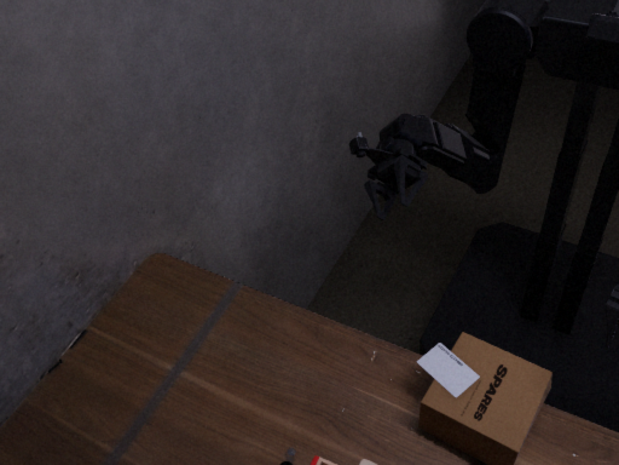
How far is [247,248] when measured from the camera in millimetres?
1783

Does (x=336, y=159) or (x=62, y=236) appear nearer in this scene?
(x=62, y=236)

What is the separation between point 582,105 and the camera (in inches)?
52.31

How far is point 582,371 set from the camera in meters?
1.775

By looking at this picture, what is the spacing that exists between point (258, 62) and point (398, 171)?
0.576m

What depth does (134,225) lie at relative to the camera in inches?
52.26

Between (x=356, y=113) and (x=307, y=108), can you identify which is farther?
(x=356, y=113)

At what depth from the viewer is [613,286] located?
1945 mm

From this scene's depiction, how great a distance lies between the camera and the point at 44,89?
102.7 cm

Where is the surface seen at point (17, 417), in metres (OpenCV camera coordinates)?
(-0.525, 0.332, 1.160)

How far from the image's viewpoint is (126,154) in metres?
1.240

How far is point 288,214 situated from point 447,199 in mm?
893

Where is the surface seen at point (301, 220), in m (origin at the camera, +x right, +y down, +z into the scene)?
(-0.025, -0.036, 2.045)

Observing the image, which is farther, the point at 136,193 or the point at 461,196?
the point at 461,196

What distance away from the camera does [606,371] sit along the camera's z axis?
1767 mm

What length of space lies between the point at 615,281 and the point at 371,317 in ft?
2.576

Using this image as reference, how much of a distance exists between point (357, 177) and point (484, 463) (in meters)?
1.462
